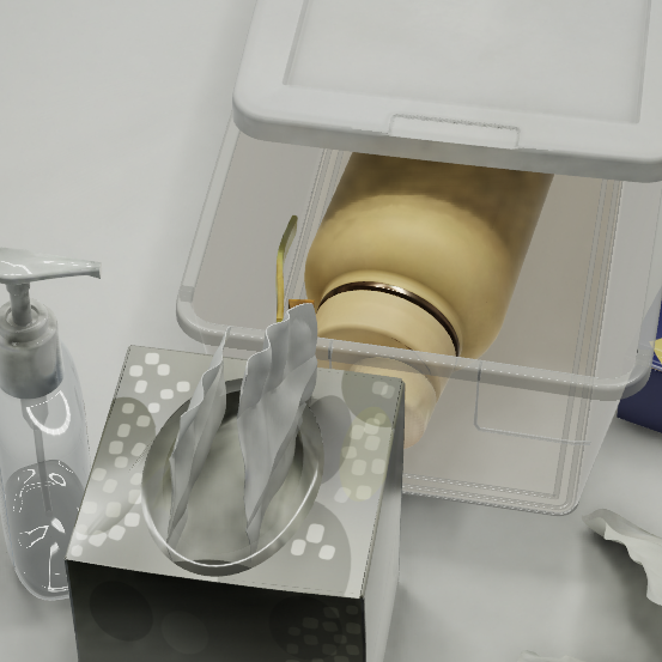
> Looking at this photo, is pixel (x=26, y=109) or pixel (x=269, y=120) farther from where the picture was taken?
Pixel (x=26, y=109), I'd say.
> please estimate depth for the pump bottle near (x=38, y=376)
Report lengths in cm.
98.4 cm from the camera.
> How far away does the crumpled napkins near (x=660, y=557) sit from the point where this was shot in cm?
Depth: 102.1 cm.
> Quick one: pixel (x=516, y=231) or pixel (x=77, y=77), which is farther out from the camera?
Pixel (x=77, y=77) is deeper.
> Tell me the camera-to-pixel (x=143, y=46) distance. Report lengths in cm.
Roughly 130.8 cm from the viewpoint.
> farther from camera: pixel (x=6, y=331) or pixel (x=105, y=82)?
Pixel (x=105, y=82) is the farther one.
